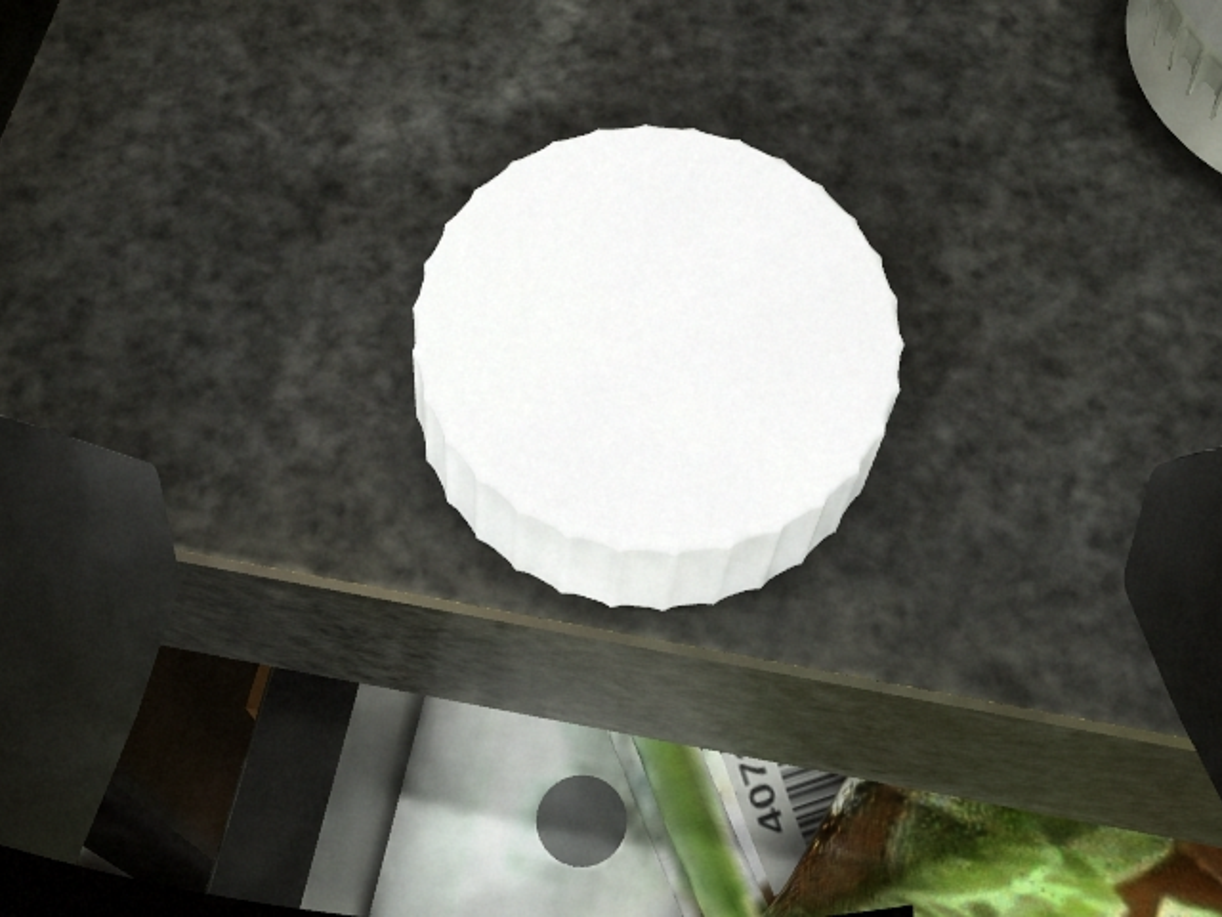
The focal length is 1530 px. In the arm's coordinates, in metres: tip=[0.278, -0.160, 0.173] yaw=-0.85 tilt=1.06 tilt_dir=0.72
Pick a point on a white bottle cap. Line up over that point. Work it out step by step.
White bottle cap: at (604, 344)
Where the gripper would land: (616, 882)
Error right in the picture ≈ -0.003 m
Error up in the picture ≈ 0.031 m
Picture right, in the arm's axes = (cos(yaw), sin(yaw)) = (cos(-0.85), sin(-0.85)) = (0.660, -0.751)
Picture up, in the arm's axes = (-sin(yaw), cos(yaw)) = (0.751, 0.660)
Move = error right × picture right + error up × picture up = -0.003 × (0.660, -0.751) + 0.031 × (0.751, 0.660) = (0.021, 0.023) m
Target = tip + move = (0.278, -0.160) + (0.021, 0.023) = (0.299, -0.137) m
Length of the move = √(0.021² + 0.023²) = 0.031 m
Already lined up (within 0.02 m)? 0.031 ≥ 0.02, so no
